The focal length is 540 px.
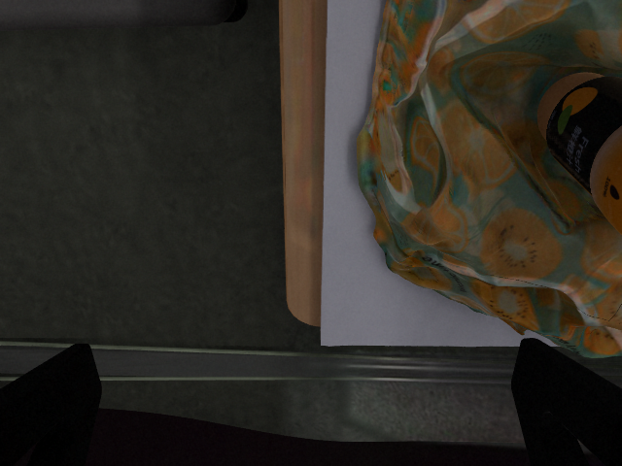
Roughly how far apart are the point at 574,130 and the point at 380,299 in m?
0.188

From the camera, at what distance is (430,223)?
30.9cm

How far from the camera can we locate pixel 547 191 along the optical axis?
0.963ft

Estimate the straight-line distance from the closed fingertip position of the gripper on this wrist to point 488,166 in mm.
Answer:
211

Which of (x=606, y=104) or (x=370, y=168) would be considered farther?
(x=370, y=168)

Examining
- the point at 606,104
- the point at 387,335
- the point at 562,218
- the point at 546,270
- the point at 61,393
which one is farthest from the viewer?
the point at 387,335

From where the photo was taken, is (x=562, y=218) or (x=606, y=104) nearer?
(x=606, y=104)

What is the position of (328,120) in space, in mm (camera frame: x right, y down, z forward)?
(11, -70, 335)

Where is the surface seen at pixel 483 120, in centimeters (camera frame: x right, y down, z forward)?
(9.4, -6.1, 29.3)

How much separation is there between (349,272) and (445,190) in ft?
0.397

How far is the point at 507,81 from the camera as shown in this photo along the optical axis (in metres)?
0.319

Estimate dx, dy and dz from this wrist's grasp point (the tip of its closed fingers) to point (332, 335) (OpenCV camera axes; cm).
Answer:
(1.8, 5.3, 31.0)

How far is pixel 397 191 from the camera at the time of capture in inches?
12.51

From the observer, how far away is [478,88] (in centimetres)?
31.9

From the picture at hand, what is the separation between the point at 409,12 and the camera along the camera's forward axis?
0.281 m

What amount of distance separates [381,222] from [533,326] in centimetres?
11.5

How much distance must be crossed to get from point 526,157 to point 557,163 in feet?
0.121

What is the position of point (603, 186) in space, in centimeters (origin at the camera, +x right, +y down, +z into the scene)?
(12.9, -2.0, 23.6)

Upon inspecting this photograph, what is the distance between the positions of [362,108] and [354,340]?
189mm

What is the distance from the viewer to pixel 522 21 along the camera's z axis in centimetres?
25.1

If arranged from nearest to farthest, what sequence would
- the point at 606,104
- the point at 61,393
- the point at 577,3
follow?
the point at 61,393 < the point at 577,3 < the point at 606,104

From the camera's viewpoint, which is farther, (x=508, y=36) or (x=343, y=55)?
(x=343, y=55)

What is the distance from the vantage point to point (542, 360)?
101 millimetres

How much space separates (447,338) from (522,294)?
108 millimetres

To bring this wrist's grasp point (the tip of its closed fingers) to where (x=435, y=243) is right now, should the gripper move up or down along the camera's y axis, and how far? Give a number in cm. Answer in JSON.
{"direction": "up", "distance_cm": 2.2}

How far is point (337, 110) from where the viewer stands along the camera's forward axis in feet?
1.086

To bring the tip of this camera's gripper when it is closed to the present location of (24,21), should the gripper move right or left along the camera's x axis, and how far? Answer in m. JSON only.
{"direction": "left", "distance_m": 0.403}
